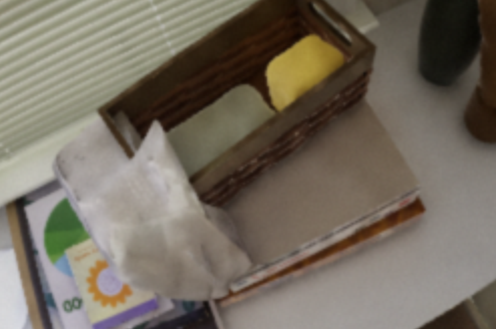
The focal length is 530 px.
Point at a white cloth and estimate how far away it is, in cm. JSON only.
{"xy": [185, 257], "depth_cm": 52.8}
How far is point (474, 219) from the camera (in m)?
0.710
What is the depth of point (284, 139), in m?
0.603
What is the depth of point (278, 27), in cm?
68.4
